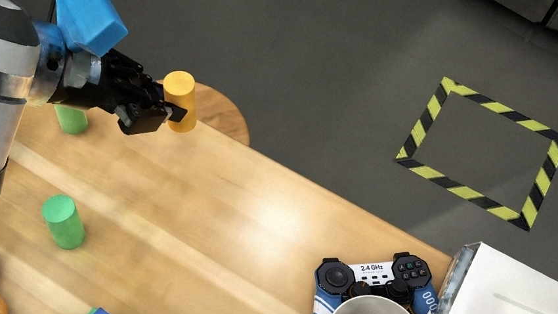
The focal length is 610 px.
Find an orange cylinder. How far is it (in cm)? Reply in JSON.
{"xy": [172, 83], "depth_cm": 71.4}
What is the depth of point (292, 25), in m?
2.46
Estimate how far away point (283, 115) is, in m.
2.21
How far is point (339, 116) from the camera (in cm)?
222.3
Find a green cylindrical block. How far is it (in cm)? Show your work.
Position in the image: (66, 236)
Endpoints: (49, 229), (79, 215)
Size in the image = √((79 - 49)² + (229 - 215)²) = 33 px
Physical size ≈ 3.8 cm
Distance = focal length × physical size / size in the image = 610 × 3.8 / 33 = 70.2 cm
